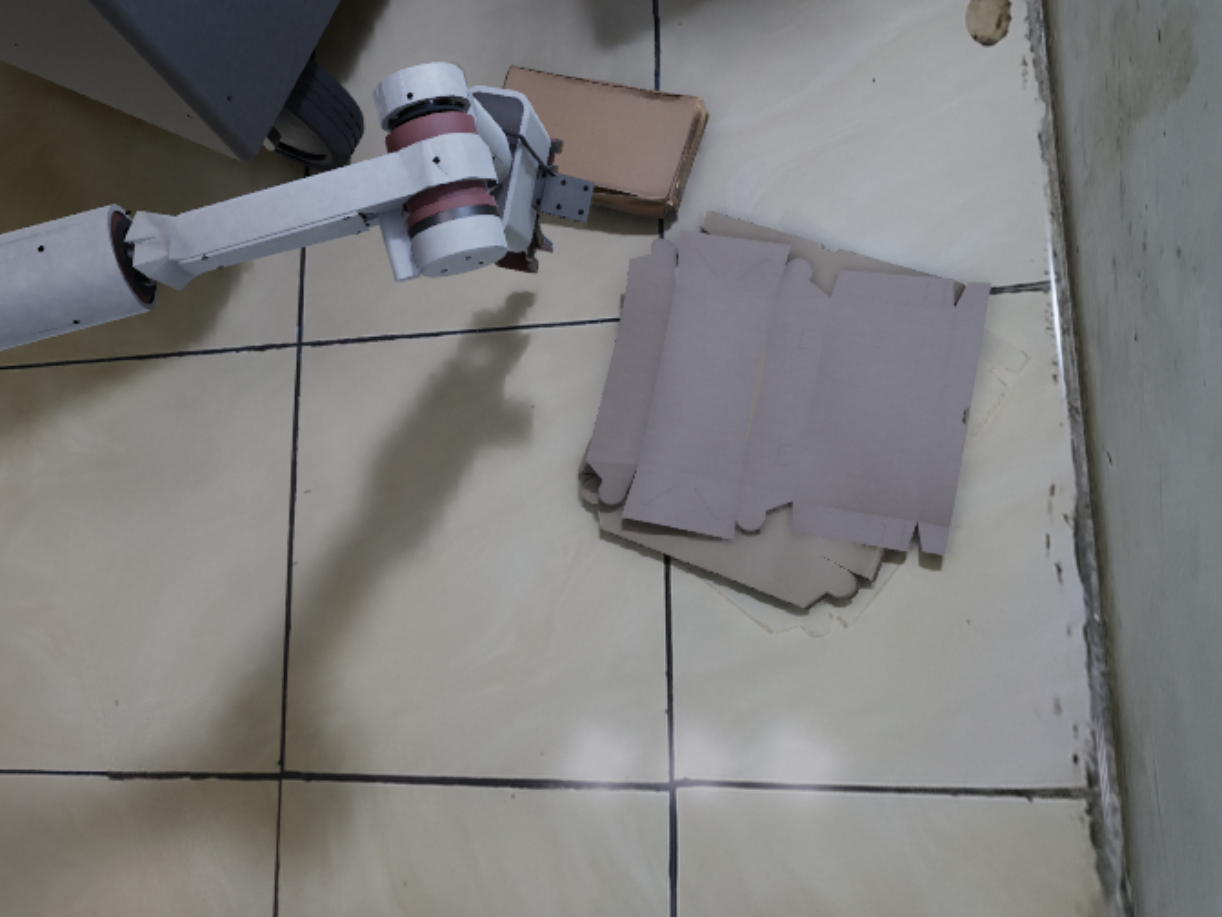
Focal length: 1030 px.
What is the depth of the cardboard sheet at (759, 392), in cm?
82.3
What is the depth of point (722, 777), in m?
0.827
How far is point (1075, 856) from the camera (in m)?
0.762
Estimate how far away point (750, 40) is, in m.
0.933
